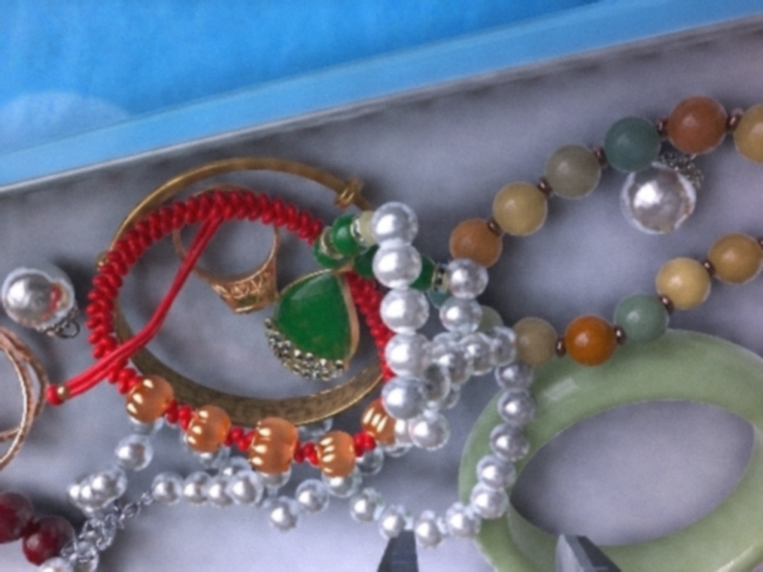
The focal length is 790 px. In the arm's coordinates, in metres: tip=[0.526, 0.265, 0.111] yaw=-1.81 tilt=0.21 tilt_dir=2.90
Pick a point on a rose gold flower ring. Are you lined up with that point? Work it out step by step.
Rose gold flower ring: pixel (12, 343)
Where the gripper would land: (446, 282)
Offset right in the image ≈ -0.092 m
Offset up in the image ≈ -0.020 m
Image right, in the arm's axes = (cos(yaw), sin(yaw)) = (cos(-1.81), sin(-1.81)) = (-0.237, -0.972)
Image up, in the arm's axes = (-sin(yaw), cos(yaw)) = (0.972, -0.237)
Move = offset right · image right + offset up · image up = -0.092 · (-0.237, -0.972) + (-0.020) · (0.972, -0.237) = (0.002, 0.094) m
New position = tip + move = (0.526, 0.265) + (0.002, 0.094) = (0.528, 0.359) m
Distance to move = √(0.002² + 0.094²) = 0.094 m
Lined up (within 0.02 m)? 0.094 ≥ 0.02, so no
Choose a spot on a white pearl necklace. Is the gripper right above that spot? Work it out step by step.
White pearl necklace: pixel (374, 246)
Where the gripper would land: (446, 282)
Offset right in the image ≈ -0.014 m
Offset up in the image ≈ 0.005 m
Image right, in the arm's axes = (cos(yaw), sin(yaw)) = (cos(-1.81), sin(-1.81)) = (-0.237, -0.972)
Image up, in the arm's axes = (-sin(yaw), cos(yaw)) = (0.972, -0.237)
Move = offset right · image right + offset up · image up = -0.014 · (-0.237, -0.972) + 0.005 · (0.972, -0.237) = (0.008, 0.012) m
New position = tip + move = (0.526, 0.265) + (0.008, 0.012) = (0.534, 0.277) m
Distance to move = √(0.008² + 0.012²) = 0.014 m
Lined up (within 0.02 m)? 0.014 < 0.02, so yes
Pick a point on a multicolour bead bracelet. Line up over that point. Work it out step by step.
Multicolour bead bracelet: pixel (564, 175)
Where the gripper would land: (446, 282)
Offset right in the image ≈ 0.021 m
Offset up in the image ≈ 0.020 m
Image right, in the arm's axes = (cos(yaw), sin(yaw)) = (cos(-1.81), sin(-1.81)) = (-0.237, -0.972)
Image up, in the arm's axes = (-sin(yaw), cos(yaw)) = (0.972, -0.237)
Move = offset right · image right + offset up · image up = 0.021 · (-0.237, -0.972) + 0.020 · (0.972, -0.237) = (0.014, -0.025) m
New position = tip + move = (0.526, 0.265) + (0.014, -0.025) = (0.540, 0.240) m
Distance to move = √(0.014² + (-0.025)²) = 0.029 m
Lined up before moving (within 0.02 m)? 0.029 ≥ 0.02, so no
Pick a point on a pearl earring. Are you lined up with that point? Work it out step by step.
Pearl earring: pixel (669, 176)
Where the gripper would land: (446, 282)
Offset right in the image ≈ 0.040 m
Offset up in the image ≈ 0.020 m
Image right, in the arm's axes = (cos(yaw), sin(yaw)) = (cos(-1.81), sin(-1.81)) = (-0.237, -0.972)
Image up, in the arm's axes = (-sin(yaw), cos(yaw)) = (0.972, -0.237)
Move = offset right · image right + offset up · image up = 0.040 · (-0.237, -0.972) + 0.020 · (0.972, -0.237) = (0.010, -0.044) m
New position = tip + move = (0.526, 0.265) + (0.010, -0.044) = (0.536, 0.221) m
Distance to move = √(0.010² + (-0.044)²) = 0.045 m
Lined up (within 0.02 m)? 0.045 ≥ 0.02, so no
